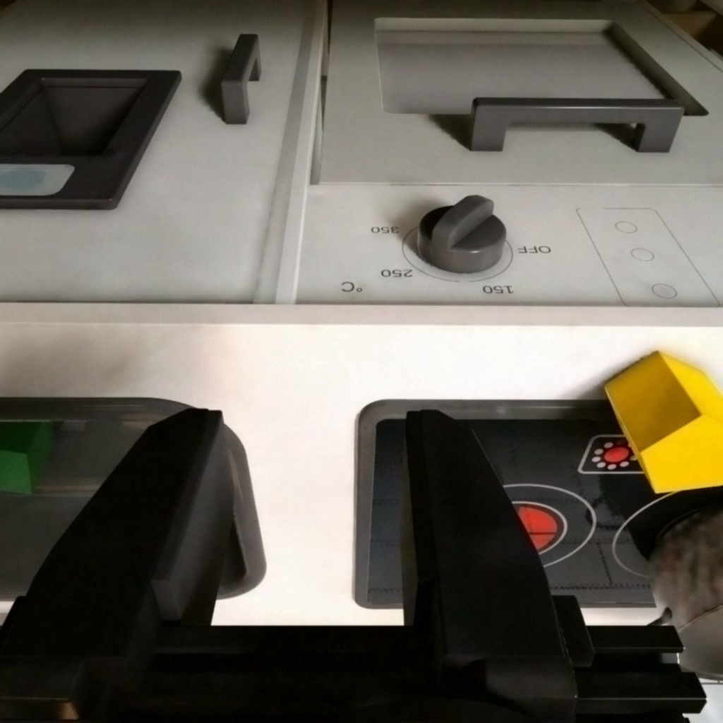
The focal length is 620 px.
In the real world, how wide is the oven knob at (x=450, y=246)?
1.6 in
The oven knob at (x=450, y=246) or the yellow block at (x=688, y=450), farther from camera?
the oven knob
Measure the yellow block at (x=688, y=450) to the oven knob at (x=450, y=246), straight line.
4.8 in
